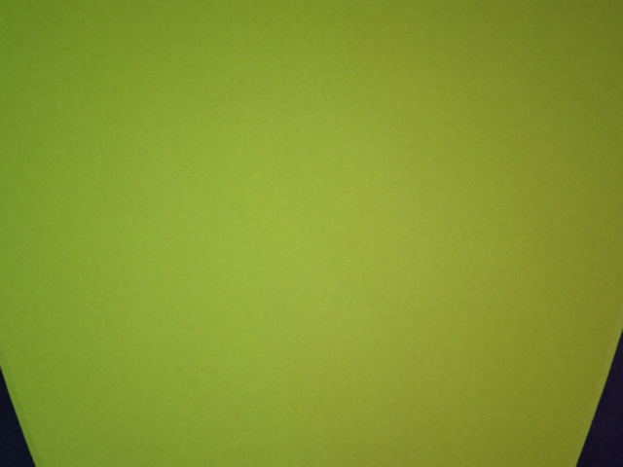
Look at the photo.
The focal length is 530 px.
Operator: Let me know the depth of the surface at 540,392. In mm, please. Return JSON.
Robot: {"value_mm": 71}
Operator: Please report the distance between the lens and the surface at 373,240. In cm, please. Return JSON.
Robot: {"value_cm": 7.5}
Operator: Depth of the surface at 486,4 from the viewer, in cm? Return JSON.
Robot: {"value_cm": 7.2}
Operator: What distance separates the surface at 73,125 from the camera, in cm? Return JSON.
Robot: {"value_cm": 6.9}
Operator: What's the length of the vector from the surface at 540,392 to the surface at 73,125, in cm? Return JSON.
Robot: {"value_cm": 7.1}
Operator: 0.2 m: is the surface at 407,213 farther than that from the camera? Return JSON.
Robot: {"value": false}
